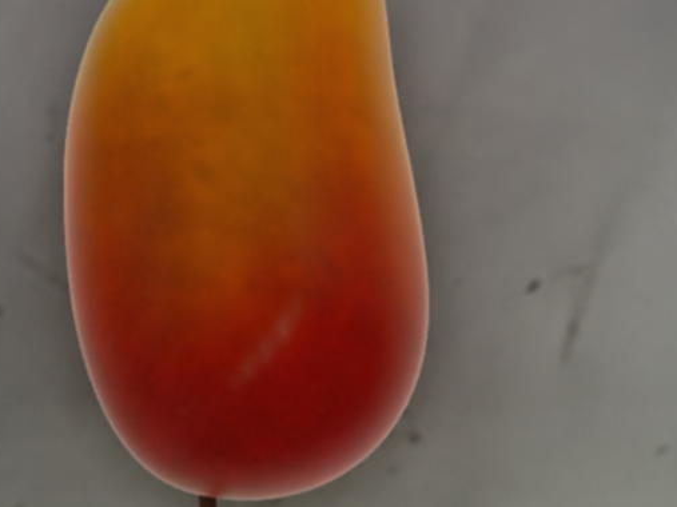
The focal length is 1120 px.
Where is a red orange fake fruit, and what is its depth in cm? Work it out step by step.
Location: (267, 352)
Opposite edges: (69, 279), (420, 222)
Span in pixels = √((420 − 69)² + (279 − 222)²) = 356 px
True span ≈ 4.6 cm
Depth = focal length × true span / span in pixels = 1120 × 4.6 / 356 = 14.5 cm
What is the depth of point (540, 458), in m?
0.175
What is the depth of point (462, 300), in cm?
17.8
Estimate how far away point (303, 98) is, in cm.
13.7
